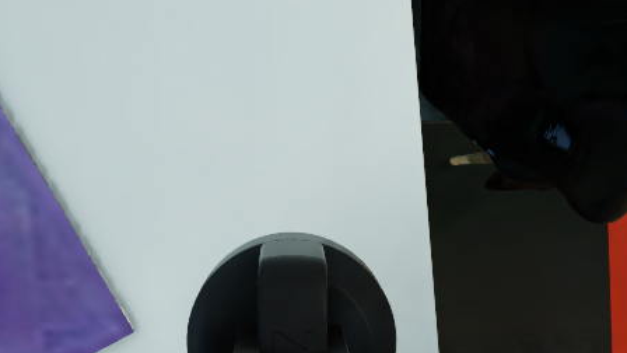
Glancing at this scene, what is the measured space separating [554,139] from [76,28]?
40.5 centimetres

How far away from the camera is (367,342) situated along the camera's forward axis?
193mm

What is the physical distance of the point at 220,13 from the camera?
0.41 metres

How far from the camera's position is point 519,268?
1.18 m

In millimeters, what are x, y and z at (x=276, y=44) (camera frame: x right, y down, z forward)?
(-27, -94, 412)

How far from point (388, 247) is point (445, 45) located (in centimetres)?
24.2

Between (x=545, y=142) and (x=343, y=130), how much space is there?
0.23 m

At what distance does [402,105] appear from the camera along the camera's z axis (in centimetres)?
41.8

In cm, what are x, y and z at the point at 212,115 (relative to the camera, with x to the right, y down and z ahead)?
(-7.4, -4.4, 41.6)

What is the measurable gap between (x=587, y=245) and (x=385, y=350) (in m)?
1.12

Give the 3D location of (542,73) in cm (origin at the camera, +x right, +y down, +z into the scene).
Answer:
(17.3, -7.8, 44.8)

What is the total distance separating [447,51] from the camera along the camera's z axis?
57.2 centimetres

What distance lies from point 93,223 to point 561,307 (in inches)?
41.26

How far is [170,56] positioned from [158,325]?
0.20m

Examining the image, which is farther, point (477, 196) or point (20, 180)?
point (477, 196)

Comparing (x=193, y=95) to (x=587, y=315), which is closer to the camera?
(x=193, y=95)

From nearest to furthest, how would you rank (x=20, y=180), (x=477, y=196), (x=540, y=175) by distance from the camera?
(x=20, y=180)
(x=540, y=175)
(x=477, y=196)

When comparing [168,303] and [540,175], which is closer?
[168,303]

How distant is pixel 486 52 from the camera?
1.668 feet

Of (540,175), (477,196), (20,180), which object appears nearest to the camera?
(20,180)

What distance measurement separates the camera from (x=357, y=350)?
19.3cm

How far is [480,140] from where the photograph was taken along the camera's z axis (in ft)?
1.67

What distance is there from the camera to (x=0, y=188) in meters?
0.41
